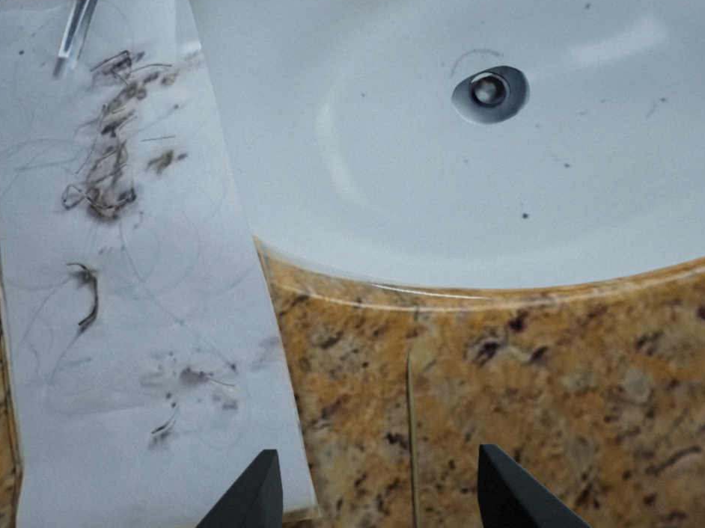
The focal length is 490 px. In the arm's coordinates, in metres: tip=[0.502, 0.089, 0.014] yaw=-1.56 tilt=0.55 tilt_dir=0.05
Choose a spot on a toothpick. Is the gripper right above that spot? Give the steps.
Toothpick: at (411, 396)
Where the gripper would land: (376, 418)
Gap right in the image ≈ 0.012 m
Gap up in the image ≈ 0.007 m
Image right, in the arm's axes = (cos(yaw), sin(yaw)) = (cos(-1.56), sin(-1.56)) = (0.011, -1.000)
Image up, in the arm's axes = (-sin(yaw), cos(yaw)) = (1.000, 0.011)
Move = gap right × image right + gap up × image up = 0.012 × (0.011, -1.000) + 0.007 × (1.000, 0.011) = (0.007, -0.012) m
Target = tip + move = (0.502, 0.089) + (0.007, -0.012) = (0.509, 0.077) m
Length of the move = √(0.007² + (-0.012)²) = 0.014 m
Lined up (within 0.02 m)? 0.014 < 0.02, so yes
